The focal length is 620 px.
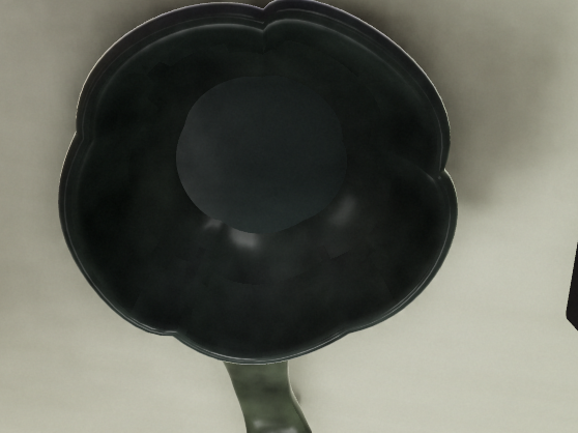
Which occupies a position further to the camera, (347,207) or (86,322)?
(86,322)

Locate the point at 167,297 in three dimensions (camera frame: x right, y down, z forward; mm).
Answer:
(-23, 16, 119)

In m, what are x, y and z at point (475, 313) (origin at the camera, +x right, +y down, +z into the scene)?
(0.045, 0.023, 0.148)

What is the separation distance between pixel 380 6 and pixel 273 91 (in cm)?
2.4

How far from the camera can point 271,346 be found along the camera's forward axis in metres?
0.12

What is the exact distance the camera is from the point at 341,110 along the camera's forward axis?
11.4cm

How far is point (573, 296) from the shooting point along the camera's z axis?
0.305ft

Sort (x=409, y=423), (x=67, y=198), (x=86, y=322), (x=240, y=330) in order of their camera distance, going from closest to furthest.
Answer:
(x=67, y=198), (x=240, y=330), (x=86, y=322), (x=409, y=423)

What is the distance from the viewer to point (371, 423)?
167 millimetres

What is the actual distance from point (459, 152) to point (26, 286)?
0.323 ft

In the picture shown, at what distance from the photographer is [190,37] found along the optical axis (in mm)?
97

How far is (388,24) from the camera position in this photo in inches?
4.45

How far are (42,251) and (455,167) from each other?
0.293ft

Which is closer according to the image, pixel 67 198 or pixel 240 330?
pixel 67 198

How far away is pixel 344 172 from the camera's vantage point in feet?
0.40

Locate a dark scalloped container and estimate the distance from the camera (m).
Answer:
[244, 231], 0.127 m

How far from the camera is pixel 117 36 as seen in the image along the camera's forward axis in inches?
4.42

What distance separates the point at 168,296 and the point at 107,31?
0.05 meters
